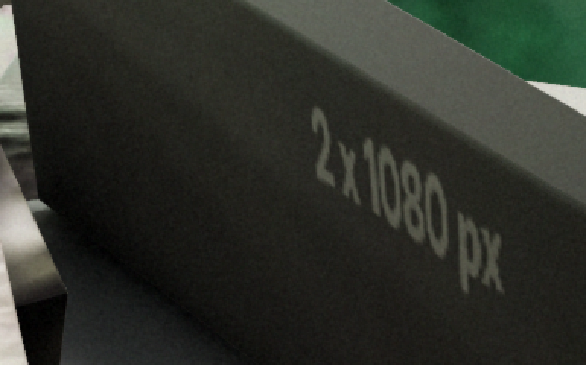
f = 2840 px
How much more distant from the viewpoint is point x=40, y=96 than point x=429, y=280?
It's 13.1 centimeters deeper.
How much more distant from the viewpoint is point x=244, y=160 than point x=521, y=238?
It's 7.8 centimeters deeper.
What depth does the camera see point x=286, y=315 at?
50.3 centimeters, roughly.
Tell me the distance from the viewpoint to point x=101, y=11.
Roughly 53.7 centimeters from the viewpoint.
